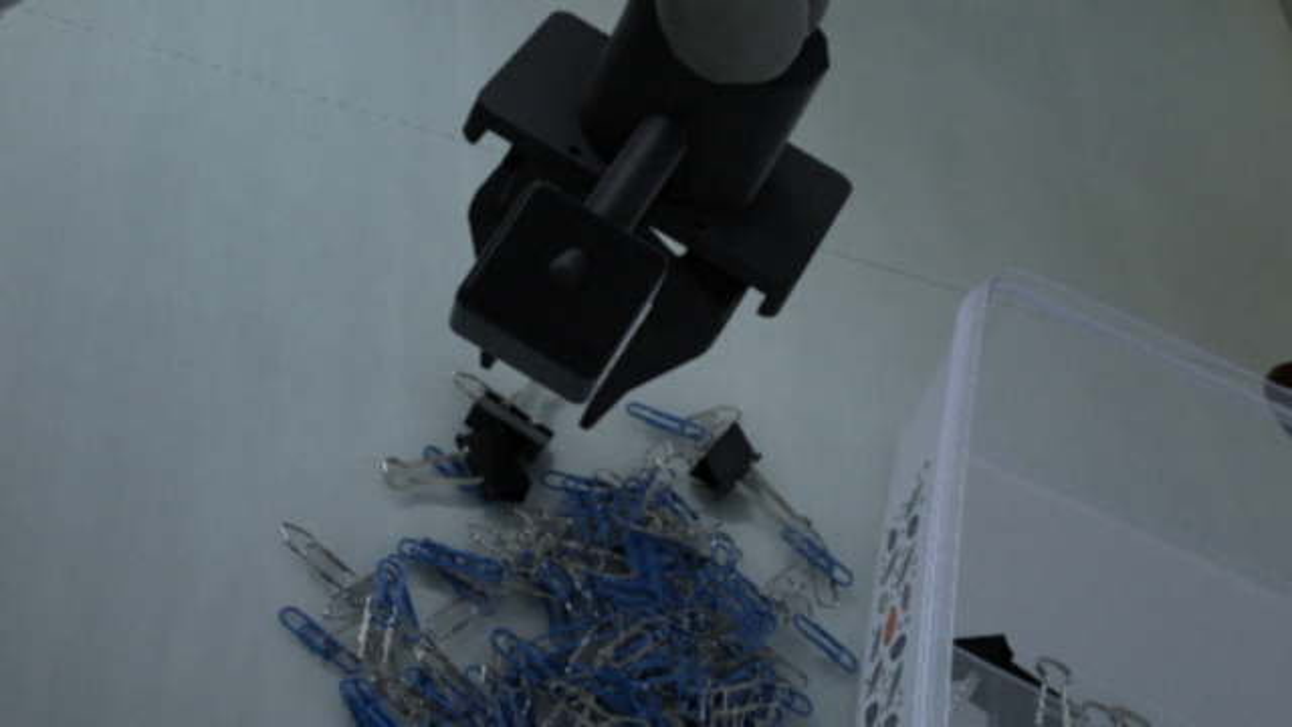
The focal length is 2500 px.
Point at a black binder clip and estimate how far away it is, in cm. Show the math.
Position in the image: (525, 439)
Opposite edges: (485, 394), (552, 437)
Apparent size = sqrt((552 - 485)^2 + (437 - 394)^2) = 80 px
True size: about 2.5 cm
Depth = focal length * true size / apparent size = 2500 * 2.5 / 80 = 78.1 cm
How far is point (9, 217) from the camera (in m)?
0.761
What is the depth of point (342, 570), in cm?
71.2
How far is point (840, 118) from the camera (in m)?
1.002
